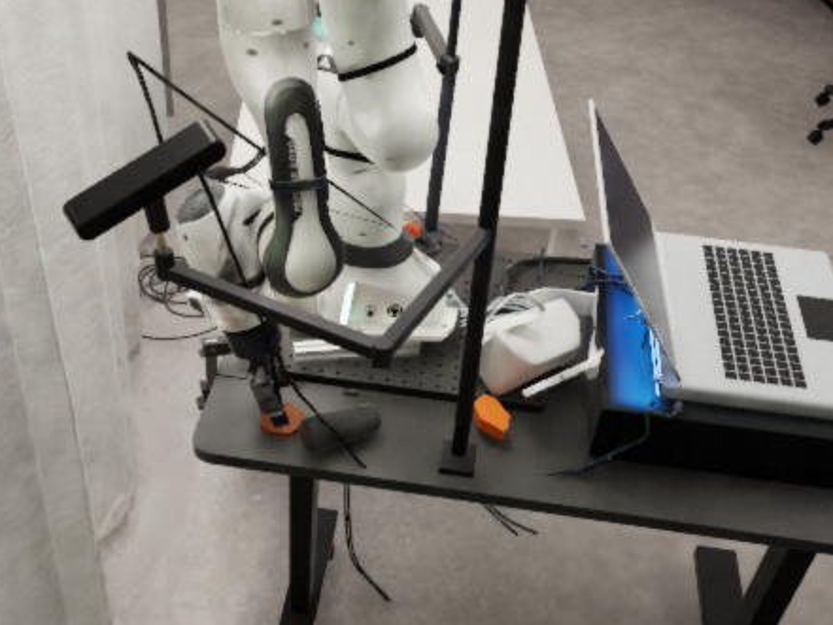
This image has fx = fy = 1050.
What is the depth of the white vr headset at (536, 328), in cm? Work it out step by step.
Physical size: about 12.3 cm
Endpoints: (520, 292), (554, 367)
Size in the image = sqrt((554 - 520)^2 + (367 - 292)^2) = 82 px
Distance = focal length * physical size / size in the image = 1050 * 12.3 / 82 = 157.5 cm
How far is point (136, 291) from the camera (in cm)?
280.9
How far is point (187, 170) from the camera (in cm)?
105.3
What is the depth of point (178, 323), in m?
3.07
